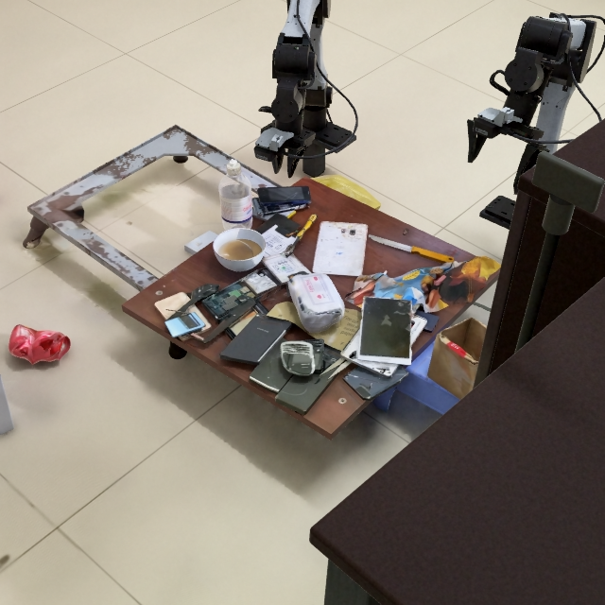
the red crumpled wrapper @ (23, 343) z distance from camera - 2.05 meters
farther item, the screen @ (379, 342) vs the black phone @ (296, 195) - the black phone
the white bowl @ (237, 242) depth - 2.13 meters
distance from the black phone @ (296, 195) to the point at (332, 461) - 0.65 meters
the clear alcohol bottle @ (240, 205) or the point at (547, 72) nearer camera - the point at (547, 72)
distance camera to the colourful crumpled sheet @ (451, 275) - 2.06 meters
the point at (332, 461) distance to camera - 1.92 meters
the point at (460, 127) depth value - 2.78 meters
